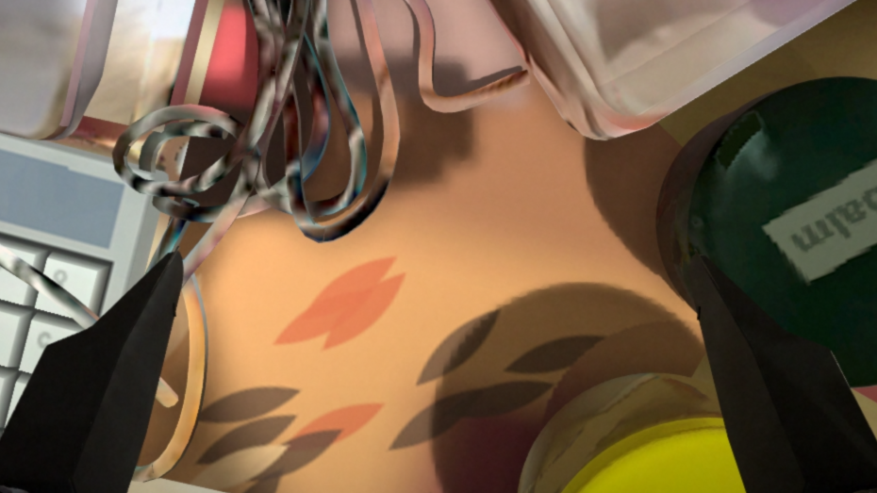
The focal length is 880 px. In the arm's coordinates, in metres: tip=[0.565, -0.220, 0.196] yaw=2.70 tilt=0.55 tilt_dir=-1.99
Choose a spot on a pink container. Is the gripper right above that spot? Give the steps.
Pink container: pixel (634, 24)
Where the gripper would land: (433, 199)
Error right in the picture ~ 0.057 m
Error up in the picture ~ 0.052 m
Picture right, in the arm's axes = (cos(yaw), sin(yaw)) = (cos(2.70), sin(2.70)) = (-0.904, 0.427)
Picture up, in the arm's axes = (-sin(yaw), cos(yaw)) = (-0.427, -0.904)
Move = error right * picture right + error up * picture up = 0.057 * (-0.904, 0.427) + 0.052 * (-0.427, -0.904) = (-0.074, -0.023) m
New position = tip + move = (0.565, -0.220) + (-0.074, -0.023) = (0.491, -0.243) m
Distance to move = sqrt((-0.074)**2 + (-0.023)**2) = 0.077 m
Lined up (within 0.02 m)? 0.077 >= 0.02, so no
